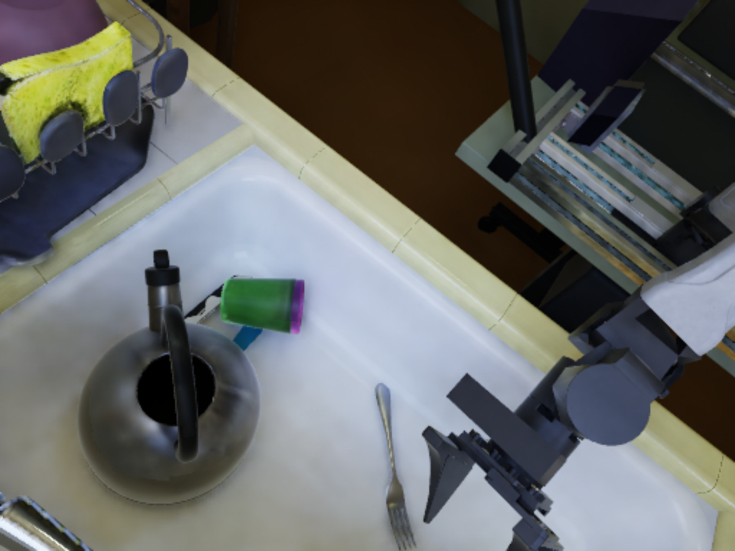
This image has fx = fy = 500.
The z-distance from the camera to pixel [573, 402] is fourteen inches.
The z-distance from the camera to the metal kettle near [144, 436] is eighteen inches.
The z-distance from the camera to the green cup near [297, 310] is twenty-five inches.
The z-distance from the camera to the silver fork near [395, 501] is twenty-five inches.
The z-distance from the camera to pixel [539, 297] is forty-five inches.
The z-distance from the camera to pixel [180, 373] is sixteen inches.
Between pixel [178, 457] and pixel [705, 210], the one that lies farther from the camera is pixel [705, 210].
